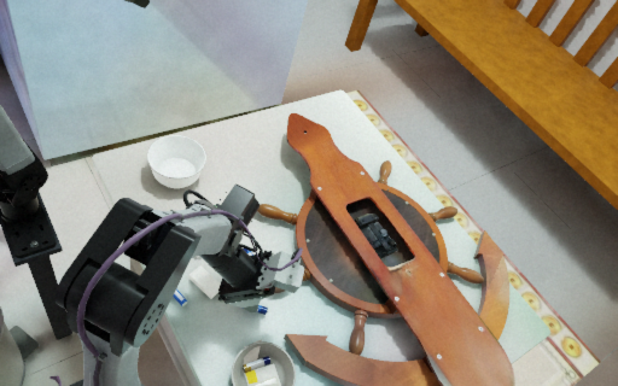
depth reading for the round container @ column 281, row 358:
89.2 cm.
the surface at column 448, row 292 depth:
100.5 cm.
the white round bowl @ column 170, row 161 observed depth:
112.5 cm.
measured depth of the surface at column 179, row 142:
111.6 cm.
distance camera to the surface at column 499, row 16:
223.1 cm.
camera range to the surface at column 540, row 99:
189.1 cm.
direct distance the surface at column 592, row 47–the white round bowl @ column 170, row 161:
180.8 cm.
more remote of the surface at column 535, row 5 and the surface at column 359, row 185:
The surface at column 535, row 5.
